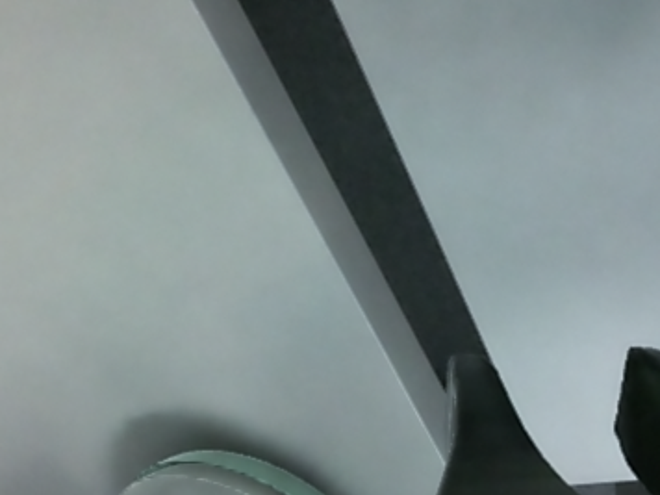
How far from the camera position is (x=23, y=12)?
0.798 ft

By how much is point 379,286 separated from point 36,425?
0.914 feet

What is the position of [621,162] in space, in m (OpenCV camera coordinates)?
(0.092, -0.025, 0.174)

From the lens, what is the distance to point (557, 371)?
0.679 feet

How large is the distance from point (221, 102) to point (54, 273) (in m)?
0.152

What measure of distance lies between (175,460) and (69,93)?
189mm

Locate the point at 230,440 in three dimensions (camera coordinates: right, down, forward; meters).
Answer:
(-0.055, 0.109, 0.296)

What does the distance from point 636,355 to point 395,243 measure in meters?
0.950

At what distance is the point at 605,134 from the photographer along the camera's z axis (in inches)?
6.81

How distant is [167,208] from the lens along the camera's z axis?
25.2 centimetres

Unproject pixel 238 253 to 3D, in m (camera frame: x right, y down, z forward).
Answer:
(-0.041, 0.004, 0.245)

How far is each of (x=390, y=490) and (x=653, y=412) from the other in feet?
0.617

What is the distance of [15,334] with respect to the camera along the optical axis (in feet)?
1.110

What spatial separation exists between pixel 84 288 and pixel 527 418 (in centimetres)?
23.3

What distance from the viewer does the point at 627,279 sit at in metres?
0.185

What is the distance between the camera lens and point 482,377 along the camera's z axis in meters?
0.097

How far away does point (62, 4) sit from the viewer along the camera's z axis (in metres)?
0.234

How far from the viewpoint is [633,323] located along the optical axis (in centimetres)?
18.9
